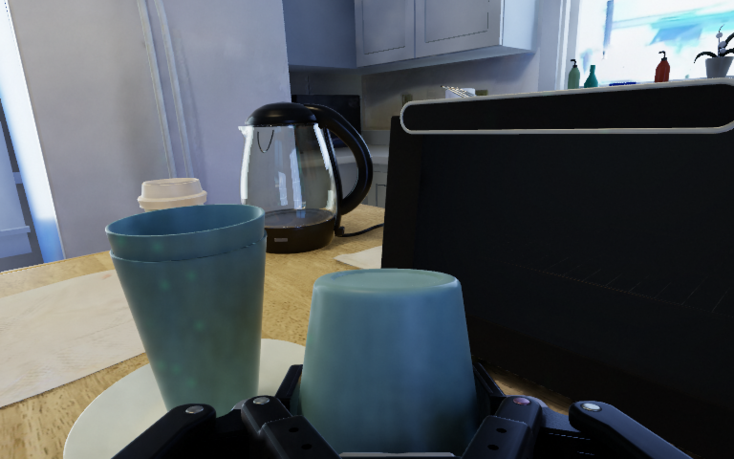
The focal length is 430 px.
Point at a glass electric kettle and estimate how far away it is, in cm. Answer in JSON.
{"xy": [284, 141], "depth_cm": 62.9}
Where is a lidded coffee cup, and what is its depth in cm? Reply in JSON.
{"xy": [169, 194], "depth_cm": 58.5}
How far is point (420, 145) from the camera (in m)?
0.369
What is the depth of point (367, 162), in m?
0.679
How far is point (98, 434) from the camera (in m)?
0.274
